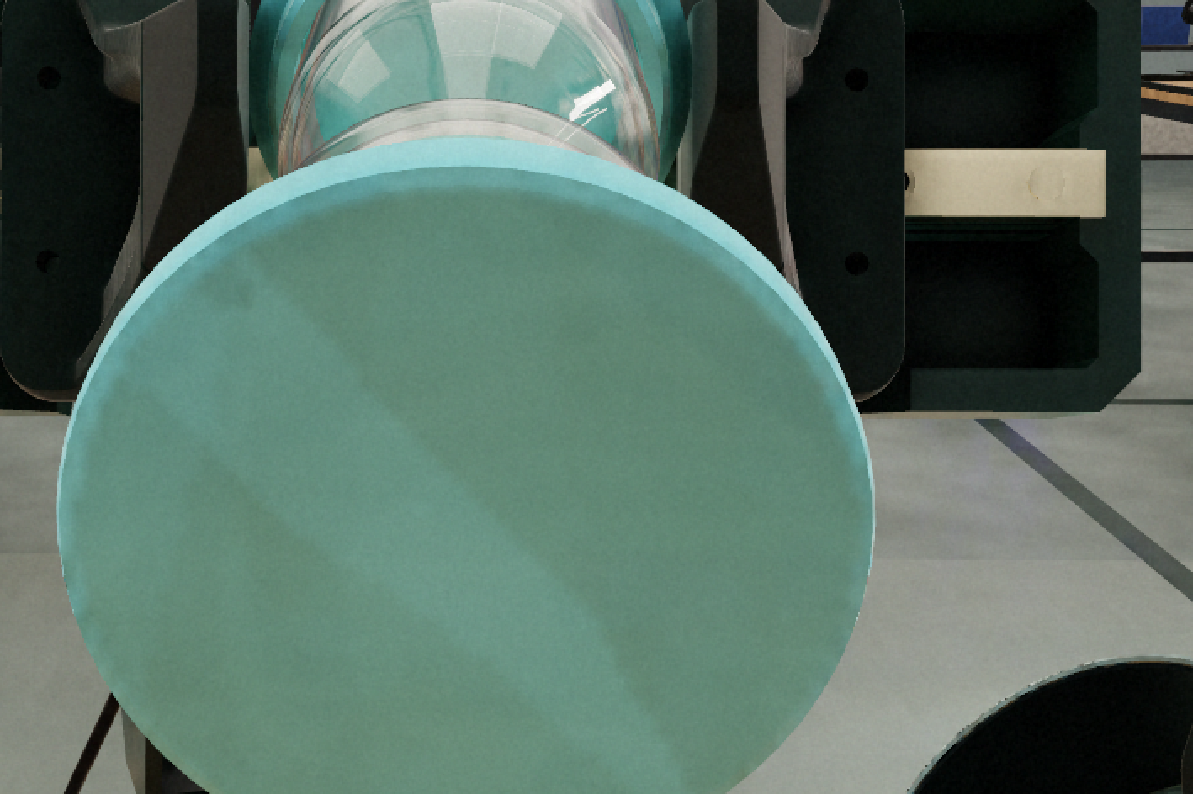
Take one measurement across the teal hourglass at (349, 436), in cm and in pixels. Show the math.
Physical size ≈ 4.3 cm
Opposite edges: (66, 436), (864, 436)
Size in pixels = 864 − 66 = 798 px
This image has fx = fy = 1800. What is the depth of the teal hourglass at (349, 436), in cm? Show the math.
Distance from the camera = focal length × physical size / size in pixels = 1800 × 4.3 / 798 = 9.7 cm
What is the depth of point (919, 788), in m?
0.433
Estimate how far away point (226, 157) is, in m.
0.180
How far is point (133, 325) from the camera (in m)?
0.095
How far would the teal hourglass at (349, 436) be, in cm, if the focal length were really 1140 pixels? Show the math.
Distance from the camera = focal length × physical size / size in pixels = 1140 × 4.3 / 798 = 6.1 cm
